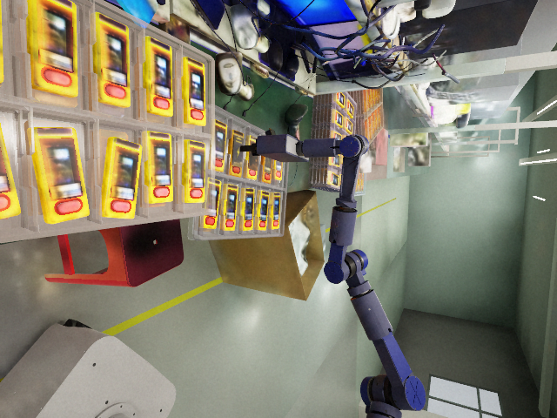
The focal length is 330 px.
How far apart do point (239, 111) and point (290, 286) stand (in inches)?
52.41

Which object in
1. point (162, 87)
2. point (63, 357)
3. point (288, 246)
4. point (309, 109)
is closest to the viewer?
point (162, 87)

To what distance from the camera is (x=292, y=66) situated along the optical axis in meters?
1.155

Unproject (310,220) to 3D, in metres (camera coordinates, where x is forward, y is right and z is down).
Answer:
(2.255, 0.214, 0.079)

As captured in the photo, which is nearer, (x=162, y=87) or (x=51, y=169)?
(x=51, y=169)

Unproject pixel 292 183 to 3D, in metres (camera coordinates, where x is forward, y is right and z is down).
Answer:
(1.375, 0.059, -0.106)

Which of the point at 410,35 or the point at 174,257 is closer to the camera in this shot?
the point at 410,35

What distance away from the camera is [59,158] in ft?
1.511

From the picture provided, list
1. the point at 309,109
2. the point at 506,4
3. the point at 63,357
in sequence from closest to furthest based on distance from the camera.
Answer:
the point at 506,4 → the point at 63,357 → the point at 309,109

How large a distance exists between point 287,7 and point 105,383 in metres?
1.385

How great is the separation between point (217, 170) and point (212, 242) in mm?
1360

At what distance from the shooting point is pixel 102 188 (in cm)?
53.1

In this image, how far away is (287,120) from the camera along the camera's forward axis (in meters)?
1.242

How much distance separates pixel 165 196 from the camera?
2.083ft

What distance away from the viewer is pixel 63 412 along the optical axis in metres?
1.072

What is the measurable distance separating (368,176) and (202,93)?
2068mm

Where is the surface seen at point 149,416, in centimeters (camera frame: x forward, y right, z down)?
(139.2, -53.8, 86.3)

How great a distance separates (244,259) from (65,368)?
116.6 centimetres

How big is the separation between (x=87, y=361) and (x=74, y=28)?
1.083 m

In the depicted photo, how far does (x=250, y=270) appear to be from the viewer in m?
2.168

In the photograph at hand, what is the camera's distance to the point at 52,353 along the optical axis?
1.166 meters

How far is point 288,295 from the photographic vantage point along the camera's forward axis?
2122 mm
